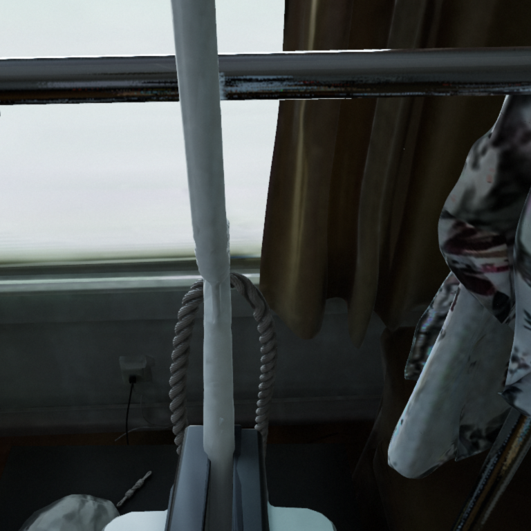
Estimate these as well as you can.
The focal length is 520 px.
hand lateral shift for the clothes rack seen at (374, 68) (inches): 2.6 right
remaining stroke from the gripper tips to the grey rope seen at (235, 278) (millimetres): 208
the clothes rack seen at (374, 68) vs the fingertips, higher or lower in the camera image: higher
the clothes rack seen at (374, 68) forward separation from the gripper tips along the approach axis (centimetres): 13.8
